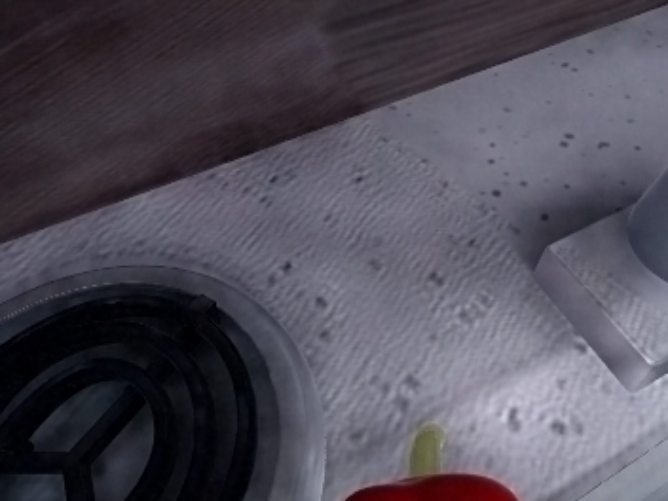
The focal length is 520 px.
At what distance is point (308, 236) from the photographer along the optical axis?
0.203 metres

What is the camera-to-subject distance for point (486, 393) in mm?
156

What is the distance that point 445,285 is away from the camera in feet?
0.597

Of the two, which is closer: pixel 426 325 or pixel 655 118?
pixel 426 325

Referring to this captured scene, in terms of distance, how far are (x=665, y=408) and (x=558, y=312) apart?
0.043 metres

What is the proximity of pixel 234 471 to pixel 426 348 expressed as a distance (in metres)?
0.069

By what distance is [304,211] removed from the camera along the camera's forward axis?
210 millimetres

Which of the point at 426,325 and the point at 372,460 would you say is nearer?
the point at 372,460

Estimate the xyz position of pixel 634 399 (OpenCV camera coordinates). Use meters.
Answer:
(0.094, 0.046, 0.149)

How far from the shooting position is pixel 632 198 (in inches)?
7.67

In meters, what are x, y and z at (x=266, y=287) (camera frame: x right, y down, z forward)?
(-0.022, 0.014, 0.191)

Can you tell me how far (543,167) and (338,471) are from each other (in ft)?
0.476

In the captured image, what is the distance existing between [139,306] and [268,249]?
0.050 m

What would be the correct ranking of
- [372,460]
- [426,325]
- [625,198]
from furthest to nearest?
[625,198] → [426,325] → [372,460]

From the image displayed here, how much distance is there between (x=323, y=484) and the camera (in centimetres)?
14.8

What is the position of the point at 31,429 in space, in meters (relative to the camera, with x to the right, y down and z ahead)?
(-0.082, 0.050, 0.156)

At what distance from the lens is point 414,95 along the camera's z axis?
24.7 cm

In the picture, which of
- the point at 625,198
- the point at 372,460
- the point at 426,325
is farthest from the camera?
the point at 625,198

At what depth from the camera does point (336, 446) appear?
15.4 cm

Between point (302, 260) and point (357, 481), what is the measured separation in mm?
81

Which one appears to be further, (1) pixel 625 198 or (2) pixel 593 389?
(1) pixel 625 198

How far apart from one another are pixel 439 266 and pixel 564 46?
0.156 meters

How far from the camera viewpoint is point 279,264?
0.196m
